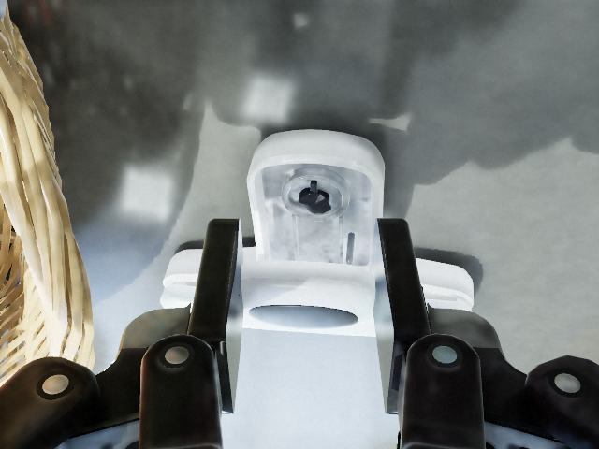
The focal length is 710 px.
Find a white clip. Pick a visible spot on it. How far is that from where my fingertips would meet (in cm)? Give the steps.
Where the fingertips would meet: at (307, 250), depth ≈ 16.0 cm
White clip: at (321, 204), depth ≈ 17.1 cm
Ahead = object depth - fingertip depth = 17.1 - 16.0 = 1.1 cm
Right of the fingertips ≈ 0.3 cm
Down from the fingertips ≈ -1.1 cm
Distance = √(ahead² + right² + down²) = √(1.1² + 0.3² + (-1.1)²) = 1.6 cm
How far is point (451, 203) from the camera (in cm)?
18.4
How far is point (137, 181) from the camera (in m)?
0.19
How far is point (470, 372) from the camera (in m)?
0.11
